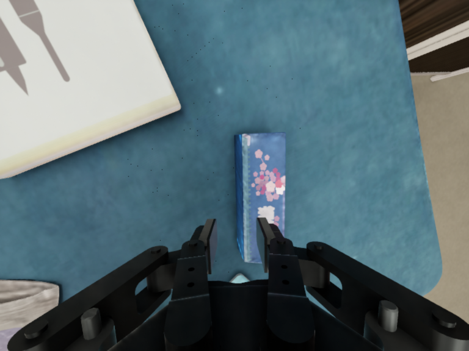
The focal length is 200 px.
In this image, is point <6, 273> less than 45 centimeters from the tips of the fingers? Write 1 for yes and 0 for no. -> 1
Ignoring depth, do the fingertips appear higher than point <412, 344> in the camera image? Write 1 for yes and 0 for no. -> 1
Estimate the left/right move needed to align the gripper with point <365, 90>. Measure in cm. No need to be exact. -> right 19 centimeters
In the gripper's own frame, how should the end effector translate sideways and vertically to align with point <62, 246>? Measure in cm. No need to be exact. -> left 21 centimeters, down 6 centimeters
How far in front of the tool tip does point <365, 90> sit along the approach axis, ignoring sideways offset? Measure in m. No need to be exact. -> 0.16 meters
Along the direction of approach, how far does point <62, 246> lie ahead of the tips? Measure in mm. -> 87 millimeters
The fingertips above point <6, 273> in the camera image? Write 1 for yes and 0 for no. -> 1
